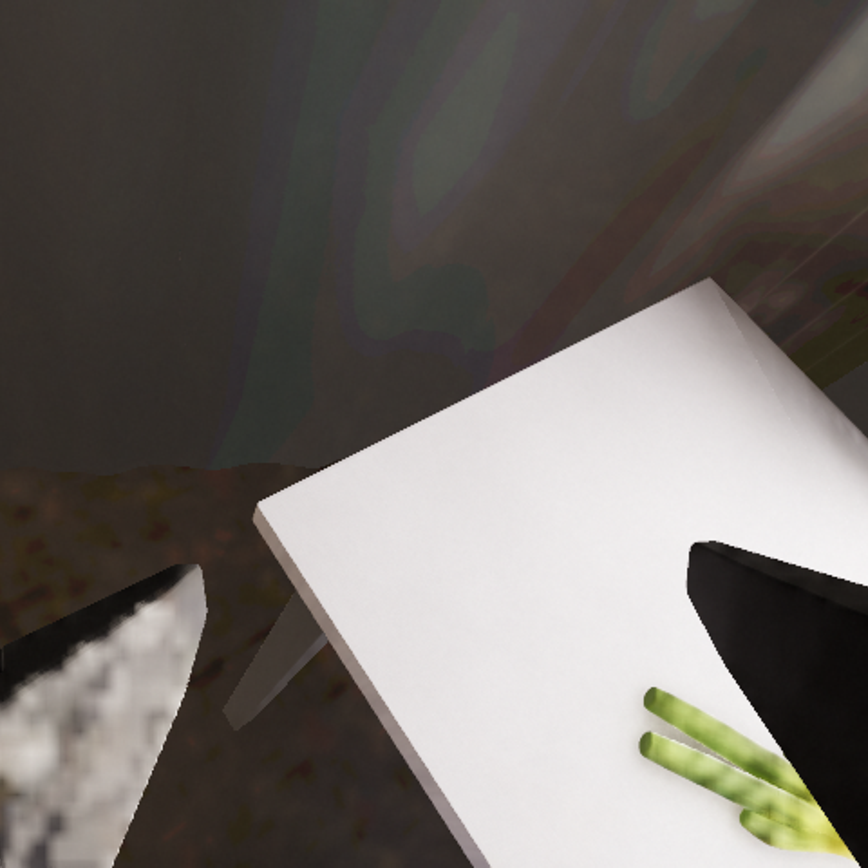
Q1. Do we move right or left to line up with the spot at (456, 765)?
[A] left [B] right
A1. [B] right

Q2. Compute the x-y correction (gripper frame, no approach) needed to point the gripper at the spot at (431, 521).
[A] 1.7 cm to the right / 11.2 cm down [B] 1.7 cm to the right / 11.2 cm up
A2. [A] 1.7 cm to the right / 11.2 cm down

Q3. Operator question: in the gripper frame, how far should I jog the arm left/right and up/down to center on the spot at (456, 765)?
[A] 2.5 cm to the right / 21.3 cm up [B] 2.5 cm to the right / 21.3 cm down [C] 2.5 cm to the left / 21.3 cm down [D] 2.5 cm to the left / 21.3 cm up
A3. [B] 2.5 cm to the right / 21.3 cm down

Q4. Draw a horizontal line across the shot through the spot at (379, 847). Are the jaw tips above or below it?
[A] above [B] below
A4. [A] above

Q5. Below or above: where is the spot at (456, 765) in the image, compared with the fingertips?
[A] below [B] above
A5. [A] below

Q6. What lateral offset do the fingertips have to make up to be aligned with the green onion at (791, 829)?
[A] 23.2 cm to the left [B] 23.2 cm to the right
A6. [B] 23.2 cm to the right

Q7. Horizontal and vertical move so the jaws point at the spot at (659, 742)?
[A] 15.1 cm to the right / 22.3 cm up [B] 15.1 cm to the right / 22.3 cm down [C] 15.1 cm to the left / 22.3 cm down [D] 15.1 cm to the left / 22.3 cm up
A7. [B] 15.1 cm to the right / 22.3 cm down

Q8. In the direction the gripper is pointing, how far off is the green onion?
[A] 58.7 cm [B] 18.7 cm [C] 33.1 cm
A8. [B] 18.7 cm

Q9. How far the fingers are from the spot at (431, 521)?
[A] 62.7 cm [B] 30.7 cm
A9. [B] 30.7 cm

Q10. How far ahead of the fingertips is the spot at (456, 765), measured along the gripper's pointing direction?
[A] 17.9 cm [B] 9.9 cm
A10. [A] 17.9 cm

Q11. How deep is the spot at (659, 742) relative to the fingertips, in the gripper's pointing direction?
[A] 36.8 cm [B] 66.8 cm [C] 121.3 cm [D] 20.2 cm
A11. [D] 20.2 cm

